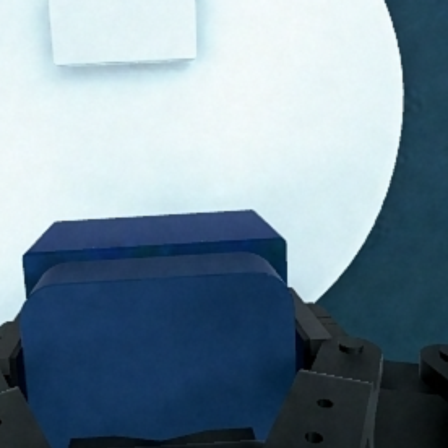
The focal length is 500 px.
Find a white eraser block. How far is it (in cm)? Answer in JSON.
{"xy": [164, 13], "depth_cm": 18.9}
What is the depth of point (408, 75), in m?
0.207
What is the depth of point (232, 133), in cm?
20.9
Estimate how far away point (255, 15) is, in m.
0.200
